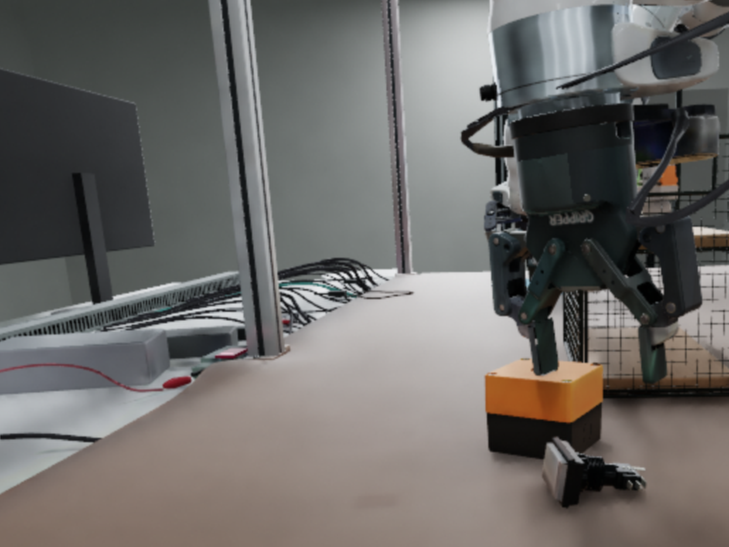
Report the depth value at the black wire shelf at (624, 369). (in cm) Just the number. 74.2
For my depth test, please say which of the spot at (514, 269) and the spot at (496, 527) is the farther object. spot at (514, 269)
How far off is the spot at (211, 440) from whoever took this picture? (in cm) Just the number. 67.6
